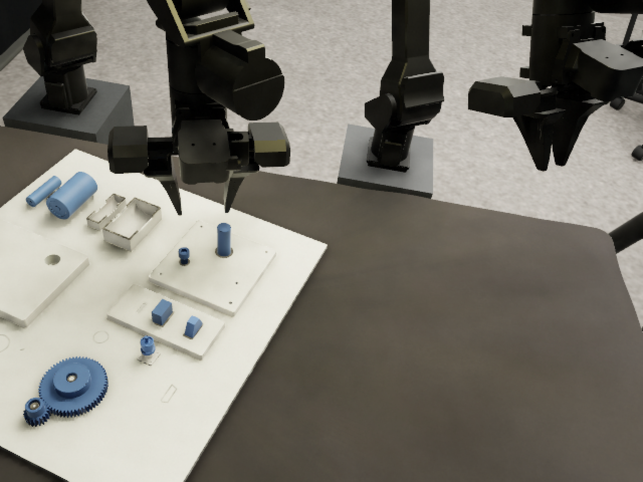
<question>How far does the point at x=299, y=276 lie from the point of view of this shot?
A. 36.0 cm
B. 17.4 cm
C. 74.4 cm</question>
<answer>C</answer>
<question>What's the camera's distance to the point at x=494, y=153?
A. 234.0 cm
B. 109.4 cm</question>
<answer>A</answer>
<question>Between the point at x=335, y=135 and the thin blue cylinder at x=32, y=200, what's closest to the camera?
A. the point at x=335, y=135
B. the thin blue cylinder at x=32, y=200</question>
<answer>B</answer>
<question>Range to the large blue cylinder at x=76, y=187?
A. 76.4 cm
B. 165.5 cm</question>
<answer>A</answer>
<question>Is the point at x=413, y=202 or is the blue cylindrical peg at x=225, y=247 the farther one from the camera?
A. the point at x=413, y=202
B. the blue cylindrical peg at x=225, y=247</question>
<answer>A</answer>
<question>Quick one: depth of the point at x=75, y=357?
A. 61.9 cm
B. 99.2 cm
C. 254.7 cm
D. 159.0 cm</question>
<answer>A</answer>
